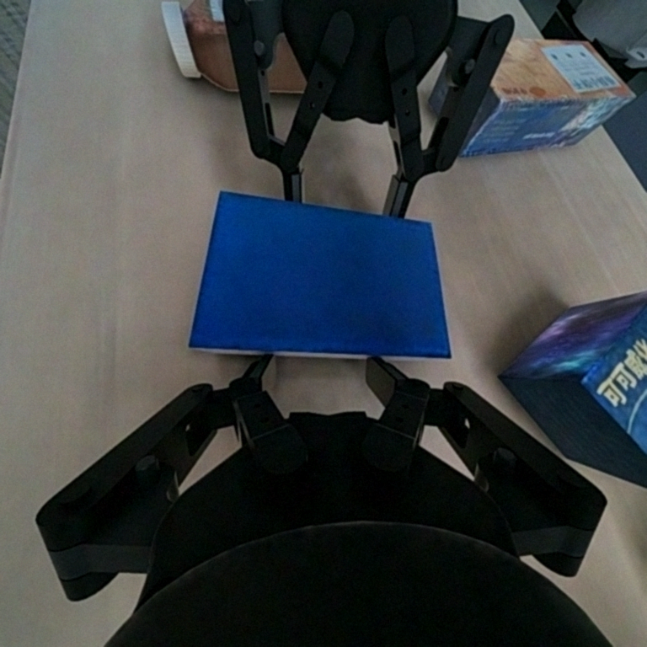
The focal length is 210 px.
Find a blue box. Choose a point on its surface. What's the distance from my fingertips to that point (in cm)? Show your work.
Where the fingertips would meet: at (322, 368), depth ~ 15.0 cm
Blue box: at (368, 270), depth ~ 14.0 cm
Forward = object depth - fingertip depth = 14.0 - 15.0 = -1.0 cm
Right of the fingertips ~ 3.1 cm
Down from the fingertips ~ -6.7 cm
Total distance = sqrt(forward**2 + right**2 + down**2) = sqrt((-1.0)**2 + 3.1**2 + (-6.7)**2) = 7.4 cm
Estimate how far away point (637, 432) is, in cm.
12.1
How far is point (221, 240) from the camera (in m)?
0.130
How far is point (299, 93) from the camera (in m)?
0.233
